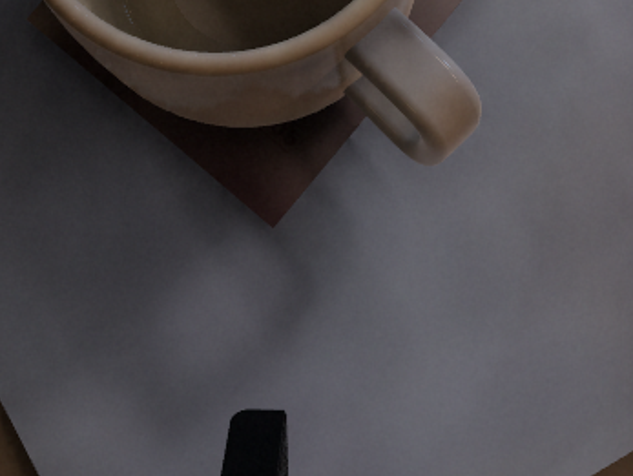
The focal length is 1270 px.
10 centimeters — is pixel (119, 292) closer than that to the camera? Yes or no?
No
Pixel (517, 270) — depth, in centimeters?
31.2 centimeters
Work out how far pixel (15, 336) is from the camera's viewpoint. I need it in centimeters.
31.3 centimeters
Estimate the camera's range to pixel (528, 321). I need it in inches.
12.2 inches
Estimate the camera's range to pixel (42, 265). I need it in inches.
12.4 inches
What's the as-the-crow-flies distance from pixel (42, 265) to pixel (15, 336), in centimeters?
1.8 centimeters
